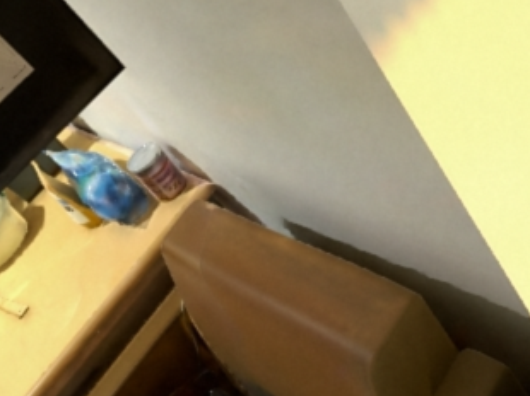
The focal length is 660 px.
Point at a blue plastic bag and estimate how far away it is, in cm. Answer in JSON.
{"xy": [94, 185], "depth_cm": 147.8}
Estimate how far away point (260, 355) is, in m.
1.139
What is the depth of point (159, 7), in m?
0.875
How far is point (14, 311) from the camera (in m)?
1.513
